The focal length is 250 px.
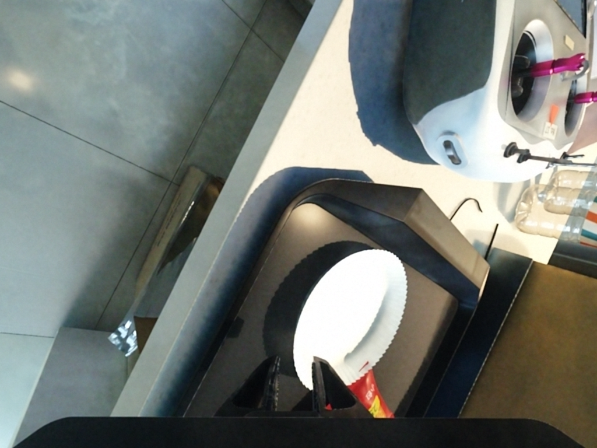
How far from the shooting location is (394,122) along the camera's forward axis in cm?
17.4

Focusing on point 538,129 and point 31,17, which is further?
point 31,17

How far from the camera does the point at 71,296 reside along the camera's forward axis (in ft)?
2.612

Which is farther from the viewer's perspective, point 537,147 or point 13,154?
point 13,154

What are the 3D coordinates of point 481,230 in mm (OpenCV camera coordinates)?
(211, 8, 293)

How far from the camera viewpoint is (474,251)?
21.9cm

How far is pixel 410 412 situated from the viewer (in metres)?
0.296

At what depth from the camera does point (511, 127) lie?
13.7cm

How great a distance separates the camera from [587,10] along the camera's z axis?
17.8 cm

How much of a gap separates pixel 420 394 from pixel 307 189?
30.8 centimetres

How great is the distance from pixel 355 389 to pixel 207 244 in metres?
0.159

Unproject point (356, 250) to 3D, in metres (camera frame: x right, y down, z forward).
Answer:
(0.041, 0.019, 0.180)

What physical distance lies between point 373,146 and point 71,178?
2.959 ft

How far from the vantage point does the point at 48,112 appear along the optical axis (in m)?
0.672

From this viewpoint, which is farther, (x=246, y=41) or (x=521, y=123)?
(x=246, y=41)

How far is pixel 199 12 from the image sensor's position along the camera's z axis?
79.4 cm

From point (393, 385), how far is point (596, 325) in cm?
20.9
